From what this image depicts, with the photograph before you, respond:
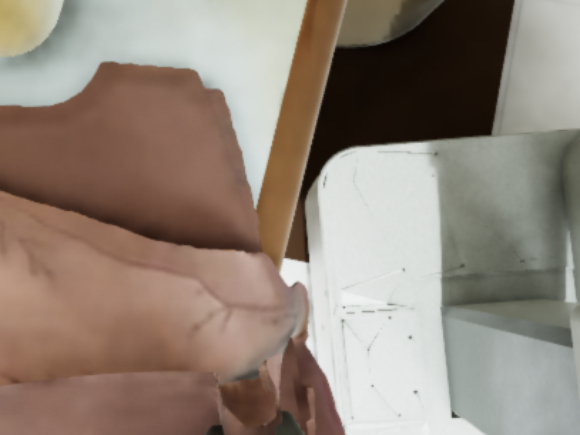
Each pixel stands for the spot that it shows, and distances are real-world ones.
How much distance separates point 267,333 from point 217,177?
0.152 feet

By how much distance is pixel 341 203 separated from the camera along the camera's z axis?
0.69 meters

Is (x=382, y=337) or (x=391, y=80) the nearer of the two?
(x=382, y=337)

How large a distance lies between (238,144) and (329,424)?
0.09m

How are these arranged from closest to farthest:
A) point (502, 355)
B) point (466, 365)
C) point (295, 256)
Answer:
point (502, 355) < point (466, 365) < point (295, 256)

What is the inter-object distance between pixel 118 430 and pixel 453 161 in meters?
0.64

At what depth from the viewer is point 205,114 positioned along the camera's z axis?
17.2 cm

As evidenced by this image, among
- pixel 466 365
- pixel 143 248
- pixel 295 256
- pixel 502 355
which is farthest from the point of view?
pixel 295 256

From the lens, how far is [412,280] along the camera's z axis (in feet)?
2.24

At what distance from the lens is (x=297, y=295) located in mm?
173

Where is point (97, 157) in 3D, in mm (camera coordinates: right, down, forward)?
(-56, -18, 169)

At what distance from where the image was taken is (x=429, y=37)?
967mm

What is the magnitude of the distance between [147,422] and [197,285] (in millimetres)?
52

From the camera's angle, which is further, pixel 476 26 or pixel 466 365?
pixel 476 26

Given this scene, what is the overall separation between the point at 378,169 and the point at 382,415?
0.28m

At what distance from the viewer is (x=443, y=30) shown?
969 millimetres

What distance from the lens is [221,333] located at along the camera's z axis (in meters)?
0.16

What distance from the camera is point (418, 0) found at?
0.76 metres

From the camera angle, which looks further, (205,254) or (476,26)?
(476,26)

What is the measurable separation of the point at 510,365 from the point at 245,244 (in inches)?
15.80

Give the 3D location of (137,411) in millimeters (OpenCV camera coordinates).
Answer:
(-28, 36, 107)

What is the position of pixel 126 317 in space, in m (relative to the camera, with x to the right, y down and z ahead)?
(-0.044, 0.027, 0.155)

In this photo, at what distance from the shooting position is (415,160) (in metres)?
0.69
